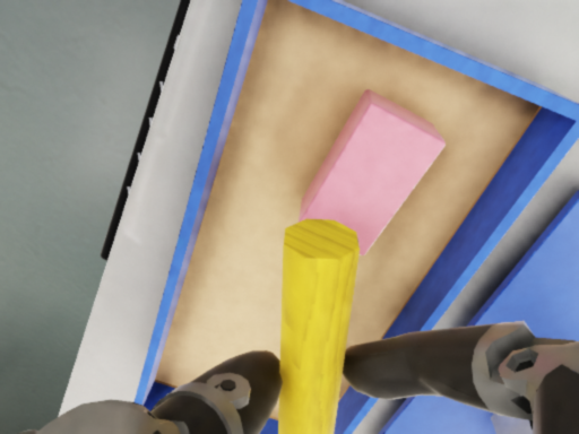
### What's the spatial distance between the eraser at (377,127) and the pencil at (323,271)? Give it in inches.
Approximately 1.6 inches.

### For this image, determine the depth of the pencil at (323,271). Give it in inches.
Approximately 2.7 inches.

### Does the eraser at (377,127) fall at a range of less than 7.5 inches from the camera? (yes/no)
Yes.

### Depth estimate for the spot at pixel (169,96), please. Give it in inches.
Approximately 4.7 inches.

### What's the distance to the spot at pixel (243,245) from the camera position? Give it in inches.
Approximately 5.1 inches.

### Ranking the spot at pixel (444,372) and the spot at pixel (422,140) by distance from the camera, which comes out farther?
The spot at pixel (422,140).

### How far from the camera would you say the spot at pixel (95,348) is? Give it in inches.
Approximately 7.0 inches.

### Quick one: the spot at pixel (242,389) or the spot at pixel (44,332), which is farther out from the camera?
The spot at pixel (44,332).

